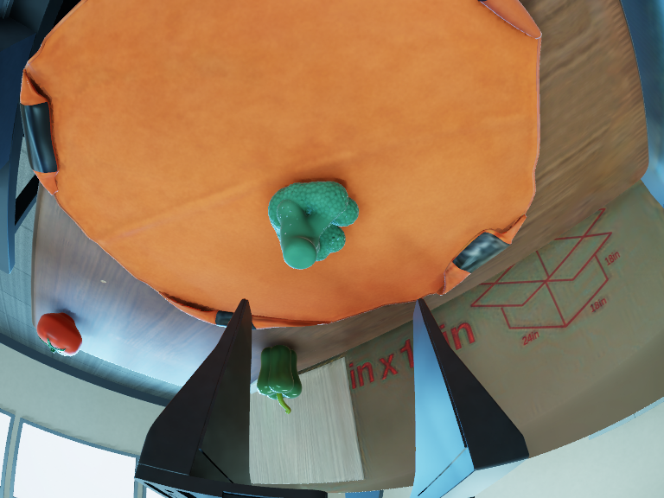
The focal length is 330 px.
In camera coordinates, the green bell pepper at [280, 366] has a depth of 31.8 cm.
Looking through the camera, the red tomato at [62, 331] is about 25.3 cm away.
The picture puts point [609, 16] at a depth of 9.9 cm.
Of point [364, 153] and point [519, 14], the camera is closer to point [519, 14].
